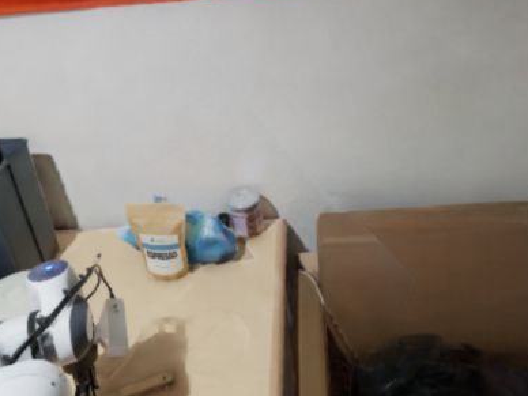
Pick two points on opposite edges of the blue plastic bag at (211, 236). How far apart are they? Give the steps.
Physical span ≈ 12.6 cm
Edges: (211, 215), (211, 264)
Span in the image = 264 - 215 = 49 px
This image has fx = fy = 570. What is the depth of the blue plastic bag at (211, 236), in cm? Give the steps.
Depth = focal length · physical span / span in the image = 570 · 12.6 / 49 = 146.6 cm
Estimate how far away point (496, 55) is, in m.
1.40
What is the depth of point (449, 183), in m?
1.58
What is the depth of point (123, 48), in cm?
141.4
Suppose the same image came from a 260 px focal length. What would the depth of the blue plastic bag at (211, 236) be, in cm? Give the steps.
Depth = focal length · physical span / span in the image = 260 · 12.6 / 49 = 66.9 cm
